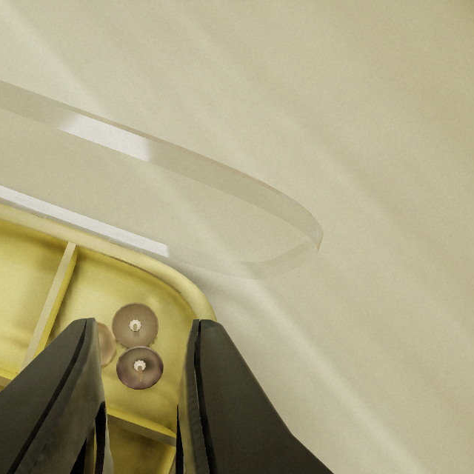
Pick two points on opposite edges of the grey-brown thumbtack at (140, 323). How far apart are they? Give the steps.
Actual size ≈ 1.0 cm
Edge pixels: (111, 327), (158, 322)
Size in pixels = √((158 − 111)² + (327 − 322)²) = 47 px
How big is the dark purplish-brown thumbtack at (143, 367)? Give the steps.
Actual size ≈ 1.0 cm
Edge pixels: (116, 367), (163, 367)
Size in pixels = 163 − 116 = 47 px
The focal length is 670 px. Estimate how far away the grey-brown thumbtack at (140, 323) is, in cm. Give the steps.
Depth = focal length × actual size ÷ size in pixels = 670 × 1.0 ÷ 47 = 14.3 cm
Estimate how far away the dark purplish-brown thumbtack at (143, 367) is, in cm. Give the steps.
Depth = focal length × actual size ÷ size in pixels = 670 × 1.0 ÷ 47 = 14.3 cm
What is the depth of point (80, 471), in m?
0.09
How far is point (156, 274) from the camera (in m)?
0.14
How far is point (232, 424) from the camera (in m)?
0.07
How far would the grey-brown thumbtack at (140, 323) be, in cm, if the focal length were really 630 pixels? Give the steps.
Depth = focal length × actual size ÷ size in pixels = 630 × 1.0 ÷ 47 = 13.4 cm
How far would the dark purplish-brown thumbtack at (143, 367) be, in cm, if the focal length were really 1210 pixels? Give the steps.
Depth = focal length × actual size ÷ size in pixels = 1210 × 1.0 ÷ 47 = 25.7 cm
